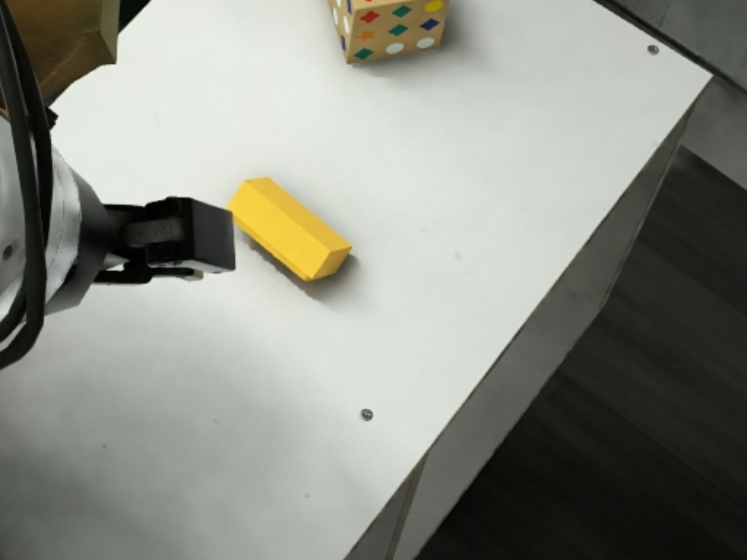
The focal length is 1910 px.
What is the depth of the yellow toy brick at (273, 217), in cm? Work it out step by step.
Actual size ≈ 7.0 cm
Edges: (238, 189), (336, 269)
Size in pixels = √((336 - 238)² + (269 - 189)²) = 127 px
Depth = focal length × actual size / size in pixels = 1910 × 7.0 / 127 = 105.3 cm
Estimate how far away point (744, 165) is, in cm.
208.2
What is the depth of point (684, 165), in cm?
209.3
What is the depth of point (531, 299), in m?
1.068
